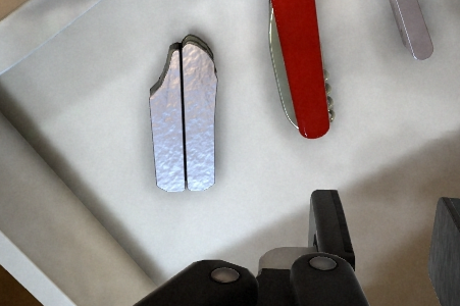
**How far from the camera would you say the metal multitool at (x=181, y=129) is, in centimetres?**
That's 33.8 centimetres.

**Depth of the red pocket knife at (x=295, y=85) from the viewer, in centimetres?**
The red pocket knife at (x=295, y=85) sits about 32.8 centimetres away.

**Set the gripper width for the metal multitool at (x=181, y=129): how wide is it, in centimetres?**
Best guess: 3.3 centimetres.

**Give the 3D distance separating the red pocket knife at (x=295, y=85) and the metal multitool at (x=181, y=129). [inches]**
About 2.5 inches apart.

